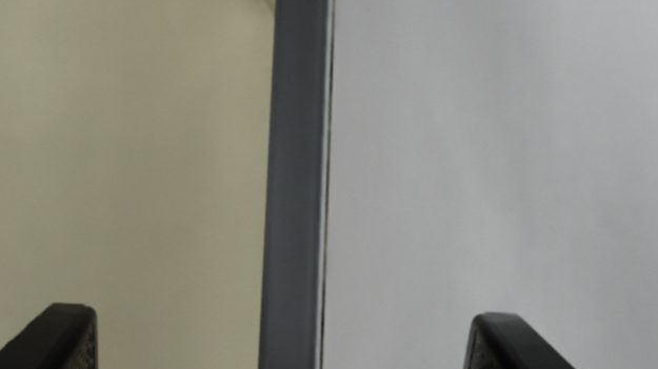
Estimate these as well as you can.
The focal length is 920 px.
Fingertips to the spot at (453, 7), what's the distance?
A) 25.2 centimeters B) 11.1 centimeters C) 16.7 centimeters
A) 25.2 centimeters

